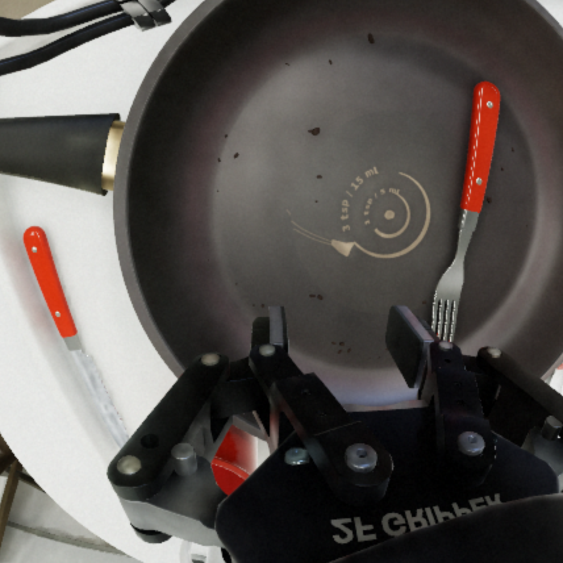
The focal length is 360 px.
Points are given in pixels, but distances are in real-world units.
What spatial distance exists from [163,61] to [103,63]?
8.4 cm

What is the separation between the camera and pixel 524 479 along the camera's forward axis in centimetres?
6.3

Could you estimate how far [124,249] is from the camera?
166 mm

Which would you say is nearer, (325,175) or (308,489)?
(308,489)

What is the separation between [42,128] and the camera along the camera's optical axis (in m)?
0.137

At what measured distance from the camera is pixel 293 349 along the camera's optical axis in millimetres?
251

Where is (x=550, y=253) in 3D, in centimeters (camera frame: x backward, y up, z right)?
(-22.1, 2.3, 20.2)

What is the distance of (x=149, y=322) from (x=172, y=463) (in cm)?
11.7

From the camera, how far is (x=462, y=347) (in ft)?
0.837

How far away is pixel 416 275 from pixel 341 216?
67 millimetres

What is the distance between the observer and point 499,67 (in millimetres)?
177

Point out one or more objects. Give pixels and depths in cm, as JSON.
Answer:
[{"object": "red handled cutlery", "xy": [468, 204], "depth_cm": 20.8}, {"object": "red handled knife", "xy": [44, 266], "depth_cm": 21.7}]

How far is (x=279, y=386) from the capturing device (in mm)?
93

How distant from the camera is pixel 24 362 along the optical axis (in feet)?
0.860

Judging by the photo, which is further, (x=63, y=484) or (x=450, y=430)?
(x=63, y=484)

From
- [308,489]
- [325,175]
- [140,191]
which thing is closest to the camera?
[308,489]

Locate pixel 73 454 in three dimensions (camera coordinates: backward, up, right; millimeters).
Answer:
(-305, -180, -218)

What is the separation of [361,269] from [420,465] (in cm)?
16.8
